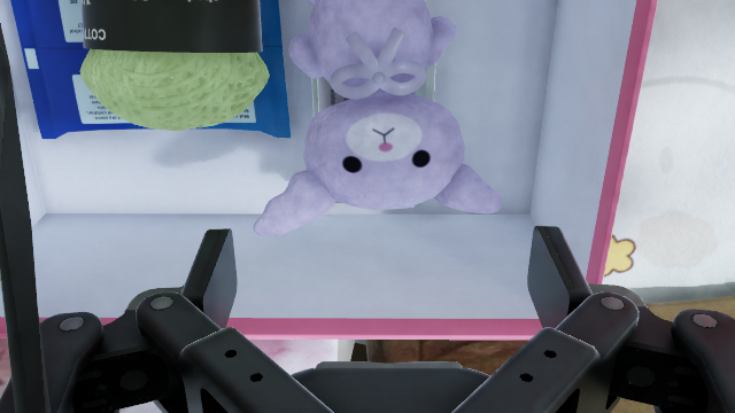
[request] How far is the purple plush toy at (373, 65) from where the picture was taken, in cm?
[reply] 27.0 centimeters.
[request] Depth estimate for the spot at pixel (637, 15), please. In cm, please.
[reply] 23.3 centimeters.
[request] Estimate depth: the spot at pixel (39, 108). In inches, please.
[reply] 13.5 inches.
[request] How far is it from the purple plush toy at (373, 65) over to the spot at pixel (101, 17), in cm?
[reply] 10.8 centimeters.
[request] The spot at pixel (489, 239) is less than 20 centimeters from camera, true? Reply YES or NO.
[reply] NO.
